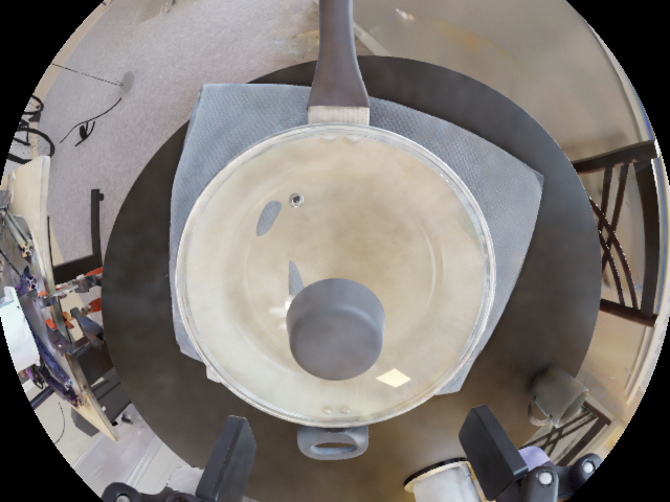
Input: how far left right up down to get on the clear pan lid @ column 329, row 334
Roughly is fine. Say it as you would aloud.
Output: one centimetre to the left and two centimetres up
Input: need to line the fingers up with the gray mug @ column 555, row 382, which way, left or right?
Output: right
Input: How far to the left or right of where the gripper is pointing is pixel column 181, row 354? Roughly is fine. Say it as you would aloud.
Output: twenty-three centimetres to the left
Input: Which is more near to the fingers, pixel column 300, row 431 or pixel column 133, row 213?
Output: pixel column 300, row 431
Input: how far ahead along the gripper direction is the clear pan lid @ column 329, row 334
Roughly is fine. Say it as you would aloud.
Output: four centimetres
